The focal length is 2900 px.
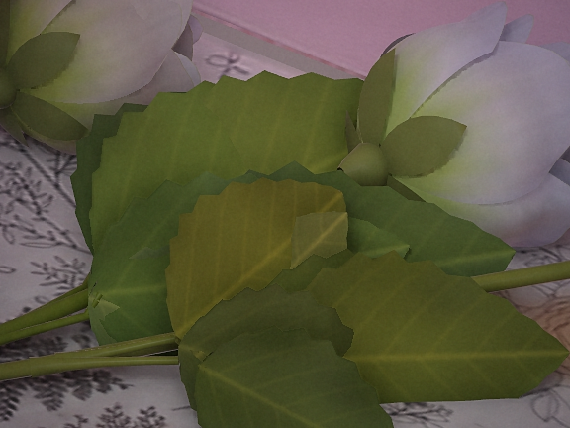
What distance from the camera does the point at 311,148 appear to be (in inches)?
29.25

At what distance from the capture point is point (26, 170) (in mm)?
765

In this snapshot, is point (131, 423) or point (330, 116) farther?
point (330, 116)

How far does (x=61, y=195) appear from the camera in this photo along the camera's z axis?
0.756m

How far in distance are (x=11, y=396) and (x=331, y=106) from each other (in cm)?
12.8

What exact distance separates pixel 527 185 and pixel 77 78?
4.77 inches

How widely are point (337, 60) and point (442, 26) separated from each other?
0.456 ft

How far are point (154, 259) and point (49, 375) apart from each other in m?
0.040

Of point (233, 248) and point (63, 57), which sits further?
point (63, 57)

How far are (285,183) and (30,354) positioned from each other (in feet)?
0.240

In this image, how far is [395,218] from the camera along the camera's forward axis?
2.334 ft

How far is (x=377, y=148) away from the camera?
0.729 metres

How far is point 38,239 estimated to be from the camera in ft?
2.414

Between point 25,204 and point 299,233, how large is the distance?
0.303 feet

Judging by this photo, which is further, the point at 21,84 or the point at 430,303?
the point at 21,84

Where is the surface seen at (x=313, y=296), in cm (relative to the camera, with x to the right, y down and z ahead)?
(0.7, 1.9, 68.1)

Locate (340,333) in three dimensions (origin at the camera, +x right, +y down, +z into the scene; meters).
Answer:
(0.013, 0.028, 0.681)

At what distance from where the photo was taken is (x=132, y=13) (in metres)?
0.760

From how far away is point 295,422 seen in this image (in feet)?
2.194

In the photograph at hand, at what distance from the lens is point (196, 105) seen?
0.735 meters

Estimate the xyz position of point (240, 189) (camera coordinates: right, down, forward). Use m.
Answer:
(-0.010, -0.006, 0.685)
